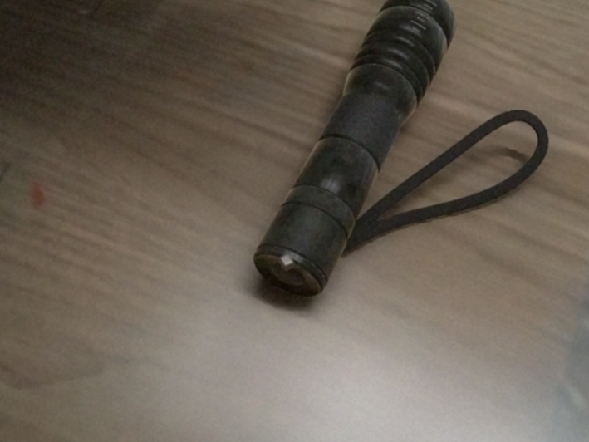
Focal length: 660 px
What distance separates the black flashlight at (395, 46) from the camera?
24.3 centimetres
From where this photo was taken, how far away is the point at (506, 409)?
20.1 centimetres
how far away is the point at (395, 98) from the camera in this shot
23.7 centimetres
Please report the distance between the lens and the point at (429, 417).
20.0 centimetres
between the point at (348, 352) and the point at (543, 186) which is further from camera
The point at (543, 186)
Say how far the black flashlight at (395, 46) is from the point at (494, 282).
9.4 centimetres
